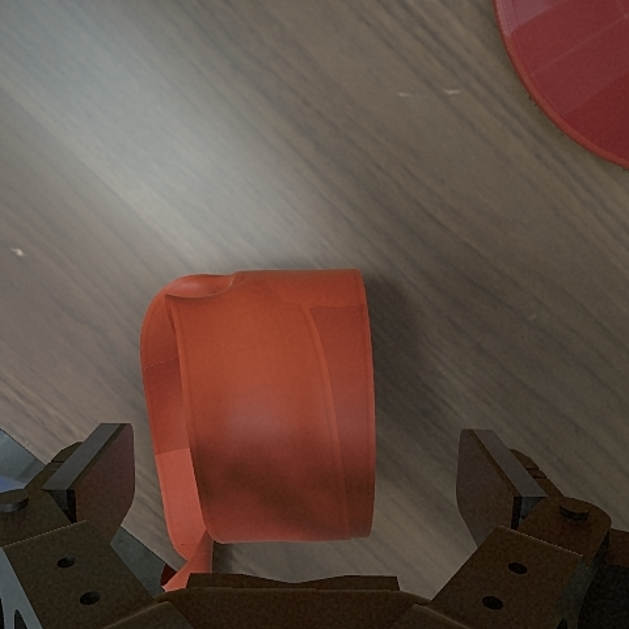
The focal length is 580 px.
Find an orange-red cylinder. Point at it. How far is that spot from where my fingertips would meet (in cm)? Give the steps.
Where the fingertips would meet: pixel (296, 453), depth ~ 15.3 cm
Orange-red cylinder: pixel (244, 404), depth ~ 15.1 cm
Forward = object depth - fingertip depth = 15.1 - 15.3 = -0.2 cm
Right of the fingertips ~ -1.4 cm
Down from the fingertips ~ -1.3 cm
Straight-line distance = sqrt(forward**2 + right**2 + down**2) = sqrt((-0.2)**2 + (-1.4)**2 + (-1.3)**2) = 1.9 cm
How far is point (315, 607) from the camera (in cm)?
7.8
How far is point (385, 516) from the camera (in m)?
0.25
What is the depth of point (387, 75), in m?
0.22
